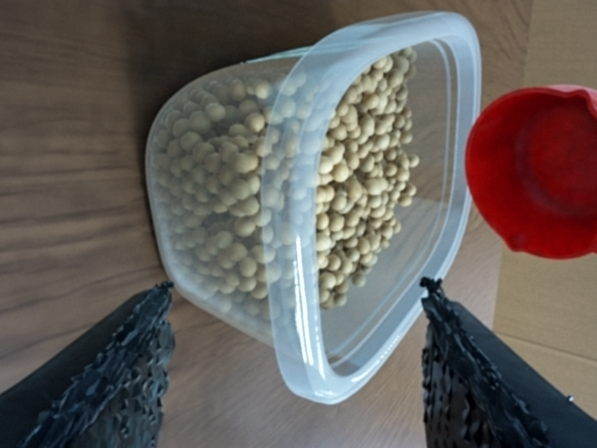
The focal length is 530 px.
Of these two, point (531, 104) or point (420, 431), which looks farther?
point (420, 431)

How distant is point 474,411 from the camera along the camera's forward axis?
66mm

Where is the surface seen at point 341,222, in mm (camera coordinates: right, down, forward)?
(17, 0, 201)

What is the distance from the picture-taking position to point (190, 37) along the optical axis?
187 millimetres

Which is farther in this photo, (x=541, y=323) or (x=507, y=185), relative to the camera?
(x=541, y=323)

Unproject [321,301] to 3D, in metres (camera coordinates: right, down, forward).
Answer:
(0.009, 0.029, 0.201)

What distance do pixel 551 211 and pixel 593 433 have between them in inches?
7.49

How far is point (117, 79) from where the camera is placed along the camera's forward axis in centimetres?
16.5

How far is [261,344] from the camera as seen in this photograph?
0.261 m

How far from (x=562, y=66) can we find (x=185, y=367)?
644 millimetres

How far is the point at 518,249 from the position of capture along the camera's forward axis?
0.213m

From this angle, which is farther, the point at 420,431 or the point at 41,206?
the point at 420,431

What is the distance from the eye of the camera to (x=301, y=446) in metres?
0.319

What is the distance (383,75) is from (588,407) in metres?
0.761

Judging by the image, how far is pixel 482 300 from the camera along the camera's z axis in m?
0.720

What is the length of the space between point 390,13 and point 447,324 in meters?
0.284

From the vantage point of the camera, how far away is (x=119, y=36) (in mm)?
163

